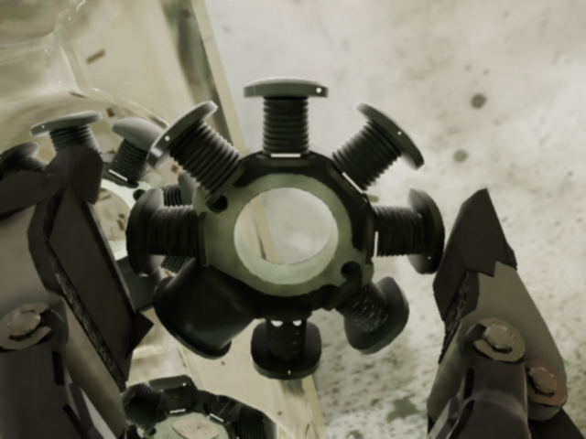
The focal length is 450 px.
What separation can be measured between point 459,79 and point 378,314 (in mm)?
139

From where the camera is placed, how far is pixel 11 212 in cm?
8.2

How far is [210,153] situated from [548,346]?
86 millimetres

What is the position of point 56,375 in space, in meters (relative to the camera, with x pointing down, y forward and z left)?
(0.024, 0.069, 0.036)

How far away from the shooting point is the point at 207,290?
0.12 meters

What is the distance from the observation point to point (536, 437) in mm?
80

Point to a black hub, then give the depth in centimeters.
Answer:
(212, 230), 12.2 centimeters

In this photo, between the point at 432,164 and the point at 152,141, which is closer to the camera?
the point at 152,141

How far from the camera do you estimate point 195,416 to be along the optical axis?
0.21m

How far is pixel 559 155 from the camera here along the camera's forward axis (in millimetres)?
227

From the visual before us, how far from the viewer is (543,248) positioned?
24.4 cm

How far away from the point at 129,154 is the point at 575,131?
21.1cm

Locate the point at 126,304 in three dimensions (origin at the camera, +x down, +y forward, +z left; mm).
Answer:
(23, 123, 46)

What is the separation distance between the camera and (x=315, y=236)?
0.788 ft

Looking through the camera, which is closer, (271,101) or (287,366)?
(271,101)

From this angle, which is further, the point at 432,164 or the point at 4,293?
the point at 432,164

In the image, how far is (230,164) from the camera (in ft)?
0.38

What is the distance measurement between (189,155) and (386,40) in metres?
0.14
